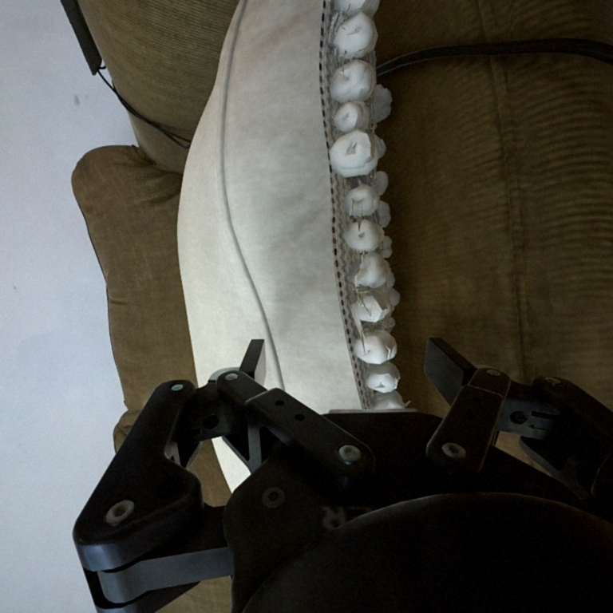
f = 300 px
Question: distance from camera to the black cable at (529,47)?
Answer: 11.8 cm

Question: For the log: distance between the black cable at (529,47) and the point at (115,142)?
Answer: 117.8 cm

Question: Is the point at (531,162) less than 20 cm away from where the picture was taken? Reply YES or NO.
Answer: YES

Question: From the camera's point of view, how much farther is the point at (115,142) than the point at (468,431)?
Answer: 88.3 cm

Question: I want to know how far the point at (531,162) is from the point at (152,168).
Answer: 71.5 cm

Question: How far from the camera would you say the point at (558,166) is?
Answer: 12.6 cm

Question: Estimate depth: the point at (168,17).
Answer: 30.4 cm

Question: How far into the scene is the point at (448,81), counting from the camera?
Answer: 14.7 cm

